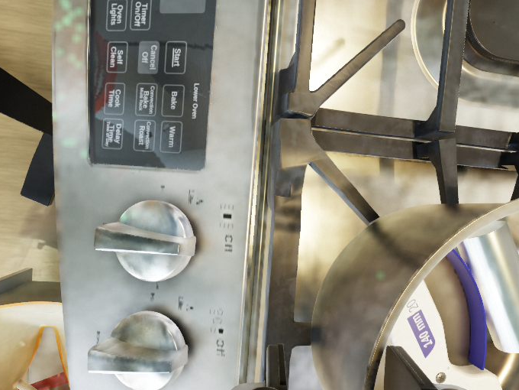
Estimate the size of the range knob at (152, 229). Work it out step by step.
Actual size ≈ 5.5 cm
Edges: (117, 271), (173, 205)
Apparent size = √((173 − 117)² + (271 − 205)²) = 87 px
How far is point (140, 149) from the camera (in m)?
0.257
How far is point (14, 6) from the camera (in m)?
1.022
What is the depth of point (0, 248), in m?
1.065
